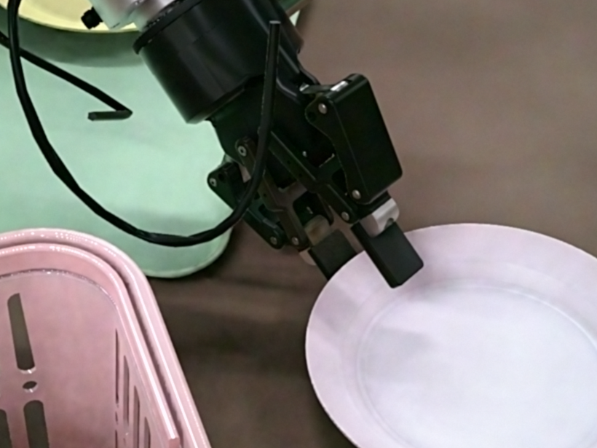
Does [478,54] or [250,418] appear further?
[478,54]

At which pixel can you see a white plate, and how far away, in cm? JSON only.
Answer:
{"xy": [515, 366], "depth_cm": 75.5}

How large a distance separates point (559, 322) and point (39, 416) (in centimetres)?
27.5

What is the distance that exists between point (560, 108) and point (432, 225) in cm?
13.8

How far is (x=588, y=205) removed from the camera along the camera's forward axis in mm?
853

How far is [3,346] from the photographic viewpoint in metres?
0.62

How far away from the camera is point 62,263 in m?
0.60

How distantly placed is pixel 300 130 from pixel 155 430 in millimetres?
231

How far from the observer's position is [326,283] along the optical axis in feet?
2.63

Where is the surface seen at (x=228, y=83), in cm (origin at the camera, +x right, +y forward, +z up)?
(-3.5, 72.7, 6.9)

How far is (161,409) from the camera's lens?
0.54 m

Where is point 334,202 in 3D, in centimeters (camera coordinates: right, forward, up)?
(1.8, 74.1, 1.1)

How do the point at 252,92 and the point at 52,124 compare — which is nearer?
the point at 252,92

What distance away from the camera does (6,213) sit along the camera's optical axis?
0.83m

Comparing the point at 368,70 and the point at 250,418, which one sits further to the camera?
the point at 368,70

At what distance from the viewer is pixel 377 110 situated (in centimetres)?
72.1

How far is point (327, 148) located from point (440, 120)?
0.575 feet

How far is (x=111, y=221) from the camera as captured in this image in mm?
689
